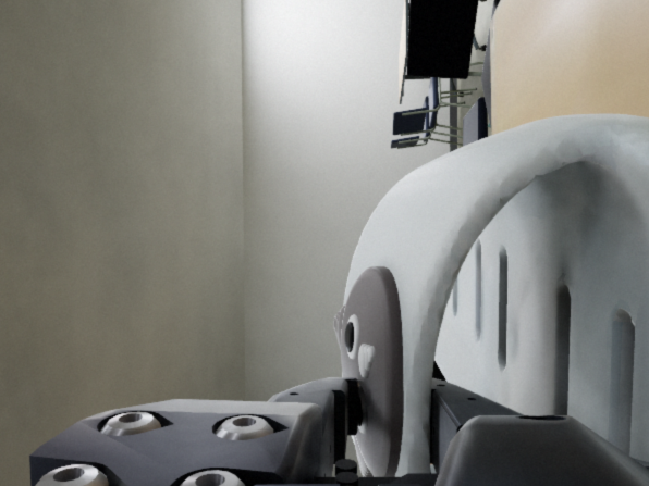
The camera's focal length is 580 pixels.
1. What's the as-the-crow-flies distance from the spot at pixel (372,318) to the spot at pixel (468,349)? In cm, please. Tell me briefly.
Roughly 11.5 cm in a straight line.
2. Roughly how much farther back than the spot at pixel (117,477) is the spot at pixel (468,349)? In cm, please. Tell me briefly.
Approximately 17.9 cm.
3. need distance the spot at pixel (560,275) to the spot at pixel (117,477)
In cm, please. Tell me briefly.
Roughly 10.7 cm in a straight line.
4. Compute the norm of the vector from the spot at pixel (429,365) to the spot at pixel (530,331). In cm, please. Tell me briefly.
roughly 5.6 cm
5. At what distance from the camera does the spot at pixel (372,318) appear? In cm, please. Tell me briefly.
11.6 cm.
